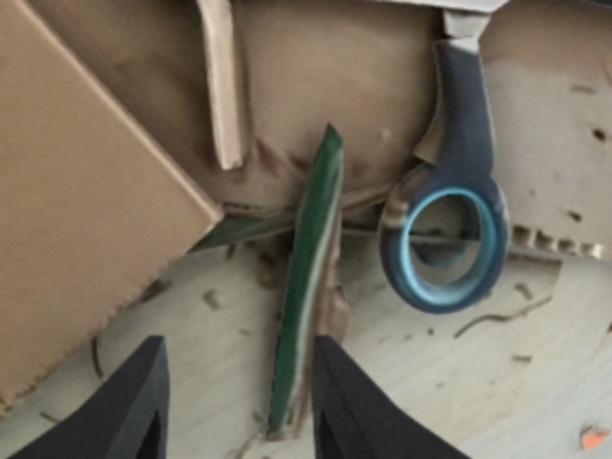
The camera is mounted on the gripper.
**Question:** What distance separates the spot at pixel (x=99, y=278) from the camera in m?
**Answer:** 0.125 meters.

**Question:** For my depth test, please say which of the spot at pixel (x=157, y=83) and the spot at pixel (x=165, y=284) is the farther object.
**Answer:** The spot at pixel (x=165, y=284).

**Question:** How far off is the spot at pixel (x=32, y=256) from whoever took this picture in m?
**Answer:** 0.122 meters.

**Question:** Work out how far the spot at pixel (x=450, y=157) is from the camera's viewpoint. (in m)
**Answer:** 0.119 meters.

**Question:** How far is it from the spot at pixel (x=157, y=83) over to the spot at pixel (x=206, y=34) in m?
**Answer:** 0.019 meters.

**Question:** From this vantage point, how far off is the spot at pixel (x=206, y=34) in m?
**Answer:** 0.103 meters.

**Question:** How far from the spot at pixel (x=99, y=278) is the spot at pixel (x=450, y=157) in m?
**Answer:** 0.085 meters.

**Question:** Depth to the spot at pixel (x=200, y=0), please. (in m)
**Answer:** 0.099 meters.

